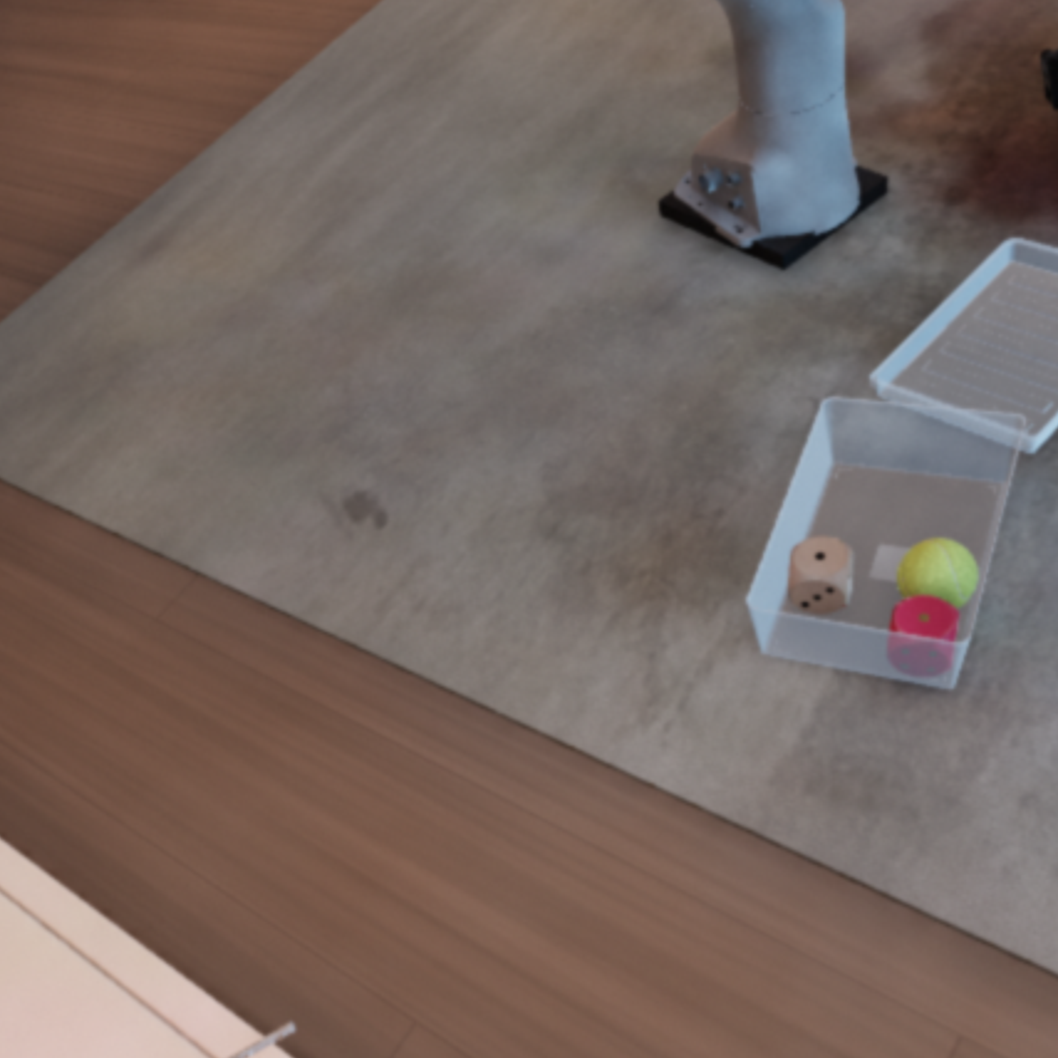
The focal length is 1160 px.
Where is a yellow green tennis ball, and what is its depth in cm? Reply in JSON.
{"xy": [942, 573], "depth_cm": 93.5}
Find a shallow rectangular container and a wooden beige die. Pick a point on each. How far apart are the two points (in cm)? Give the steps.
Shallow rectangular container: at (972, 343), depth ≈ 116.2 cm
Wooden beige die: at (823, 568), depth ≈ 97.6 cm
Difference in the image plane ≈ 31.5 cm
Depth difference = 116.2 - 97.6 = 18.6 cm
Distance = sqrt(difference in the image plane^2 + depth difference^2) = sqrt(31.5^2 + 18.6^2) = 36.6 cm
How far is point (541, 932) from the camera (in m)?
0.906
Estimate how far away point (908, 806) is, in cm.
88.5
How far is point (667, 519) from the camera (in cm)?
112.4
